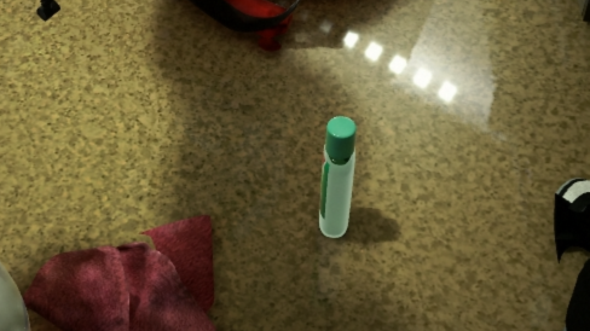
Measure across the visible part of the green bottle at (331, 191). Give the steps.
Real size: about 2.4 cm
Endpoints: (320, 190), (351, 193)
Apparent size = sqrt((351 - 320)^2 + (193 - 190)^2) = 31 px
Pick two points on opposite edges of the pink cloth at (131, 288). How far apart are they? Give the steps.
Real size: about 15.0 cm
Endpoints: (24, 294), (213, 285)
Apparent size = sqrt((213 - 24)^2 + (294 - 285)^2) = 189 px
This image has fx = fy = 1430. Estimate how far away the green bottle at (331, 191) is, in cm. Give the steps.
Depth = focal length * real size / apparent size = 1430 * 2.4 / 31 = 110.7 cm
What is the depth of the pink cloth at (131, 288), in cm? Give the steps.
Depth = focal length * real size / apparent size = 1430 * 15.0 / 189 = 113.5 cm
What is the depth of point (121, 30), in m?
1.307
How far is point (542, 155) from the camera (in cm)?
120.7
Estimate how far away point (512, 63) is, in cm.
127.9
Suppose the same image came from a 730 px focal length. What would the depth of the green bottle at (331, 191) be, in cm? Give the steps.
Depth = focal length * real size / apparent size = 730 * 2.4 / 31 = 56.5 cm
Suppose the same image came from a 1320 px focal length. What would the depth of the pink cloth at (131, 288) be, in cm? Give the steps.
Depth = focal length * real size / apparent size = 1320 * 15.0 / 189 = 104.8 cm
